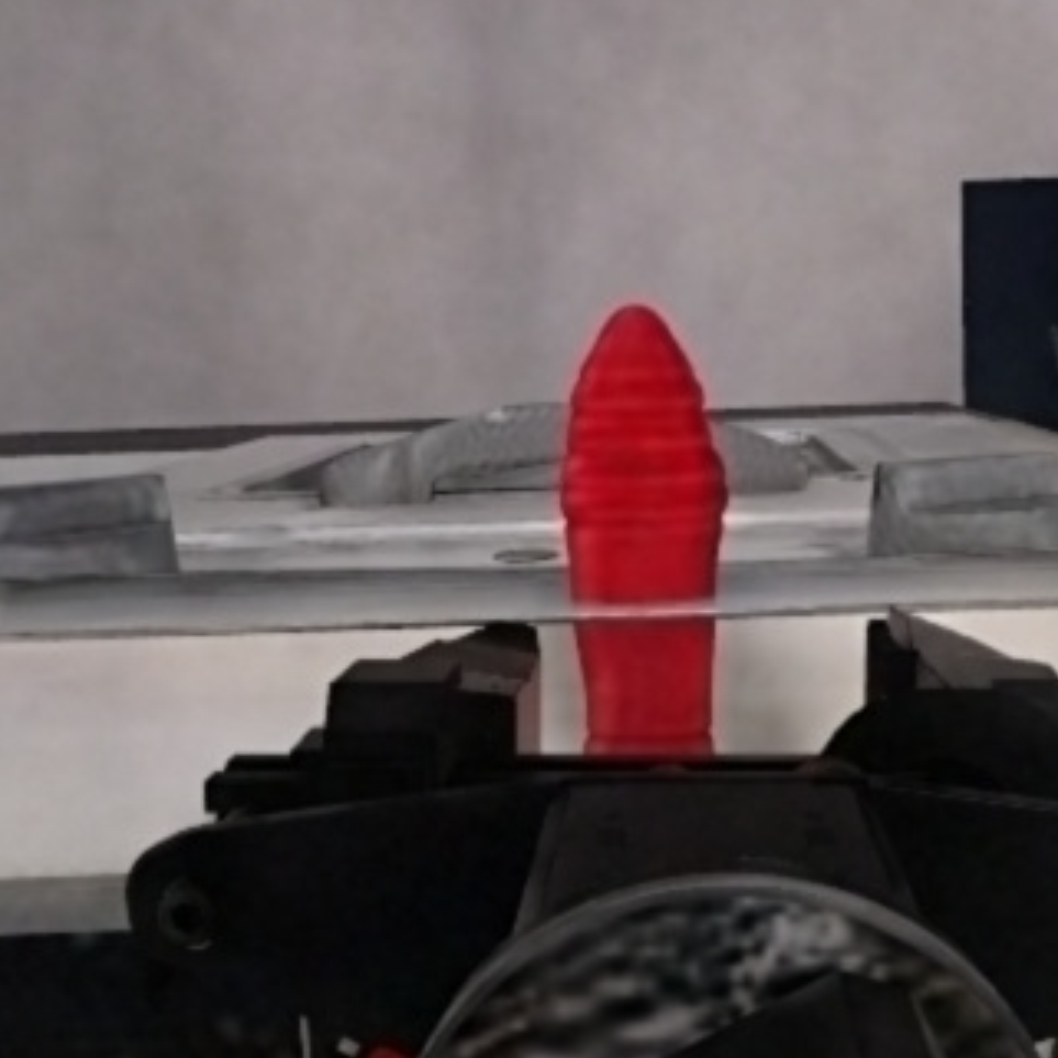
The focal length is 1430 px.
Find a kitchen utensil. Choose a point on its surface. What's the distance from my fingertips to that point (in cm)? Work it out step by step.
Where the fingertips would meet: at (700, 710), depth ≈ 18.9 cm
Kitchen utensil: at (660, 509), depth ≈ 20.1 cm
Forward = object depth - fingertip depth = 20.1 - 18.9 = 1.2 cm
Right of the fingertips ≈ -0.5 cm
Down from the fingertips ≈ -2.6 cm
Straight-line distance = sqrt(forward^2 + right^2 + down^2) = sqrt(1.2^2 + (-0.5)^2 + (-2.6)^2) = 2.9 cm
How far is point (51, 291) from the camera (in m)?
0.896
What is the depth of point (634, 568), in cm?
20.3
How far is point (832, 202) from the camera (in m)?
0.892
